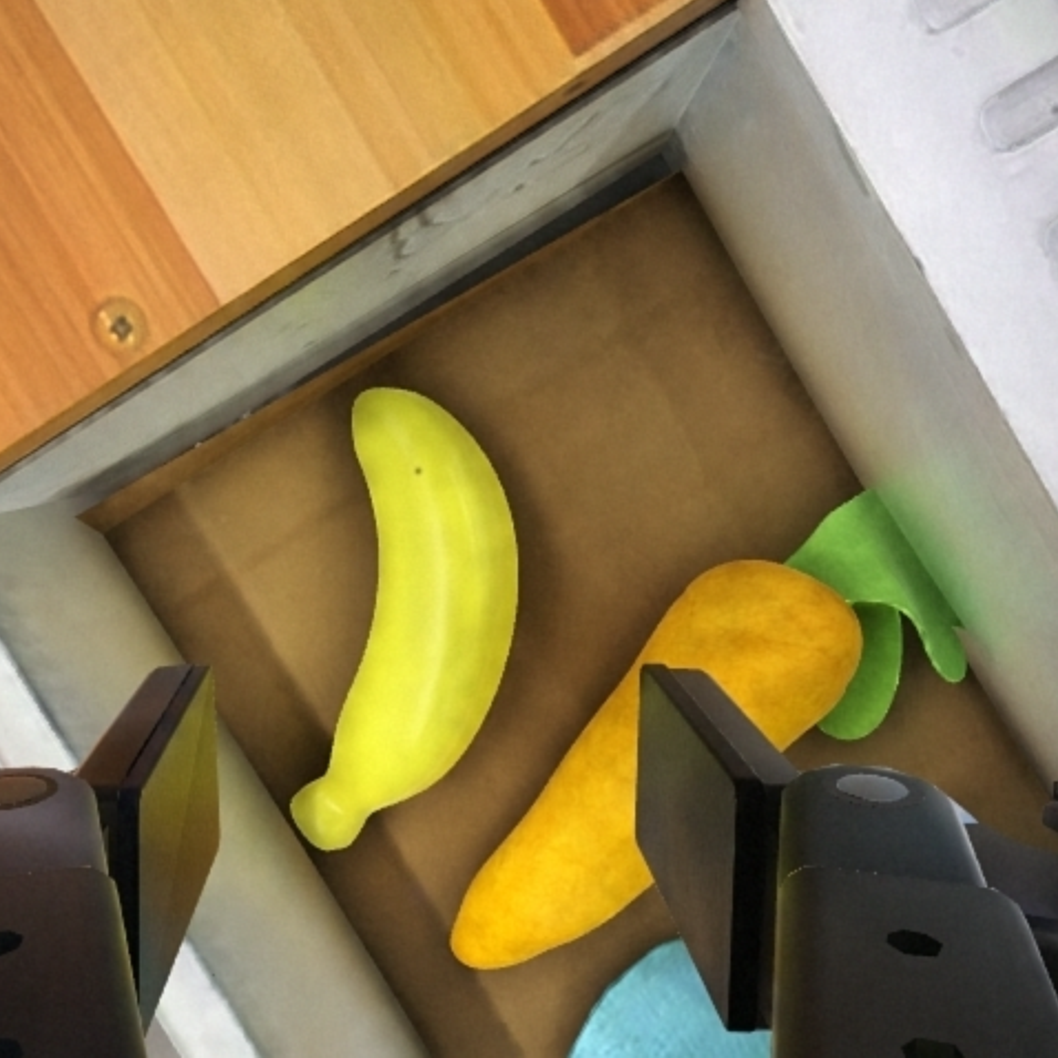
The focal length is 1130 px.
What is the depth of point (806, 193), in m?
0.19
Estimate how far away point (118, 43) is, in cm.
16.0
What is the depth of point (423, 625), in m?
0.22
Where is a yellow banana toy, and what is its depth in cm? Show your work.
Position in the image: (432, 718)
Opposite edges: (388, 805), (449, 413)
Size in pixels = sqrt((449 - 388)^2 + (805 - 413)^2) = 397 px
Real size: about 8.0 cm
Distance from the camera = focal length * real size / size in pixels = 1130 * 8.0 / 397 = 22.8 cm
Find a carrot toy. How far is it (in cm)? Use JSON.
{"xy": [811, 627], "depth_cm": 21.6}
